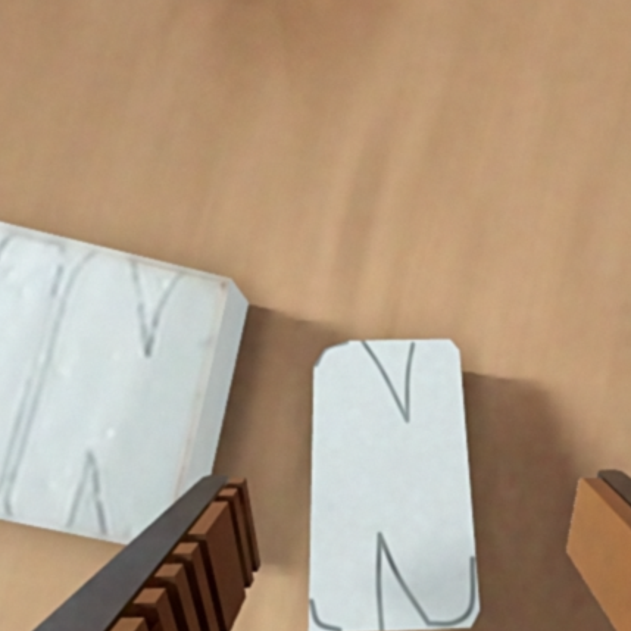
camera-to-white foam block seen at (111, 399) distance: 0.108 metres
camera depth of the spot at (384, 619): 0.066 metres
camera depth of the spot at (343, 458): 0.088 metres
